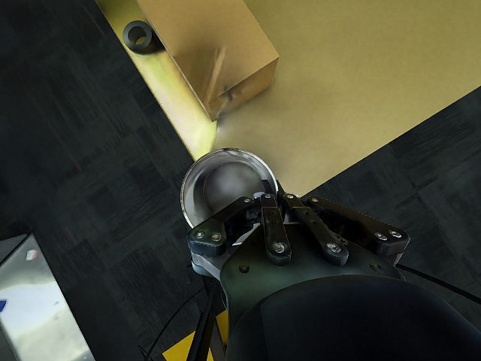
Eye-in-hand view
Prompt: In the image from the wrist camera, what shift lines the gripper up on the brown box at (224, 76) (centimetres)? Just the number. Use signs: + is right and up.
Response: [-5.5, 12.5]

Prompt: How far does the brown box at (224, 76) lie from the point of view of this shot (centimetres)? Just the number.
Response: 20.9

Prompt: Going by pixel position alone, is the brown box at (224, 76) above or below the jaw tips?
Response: above

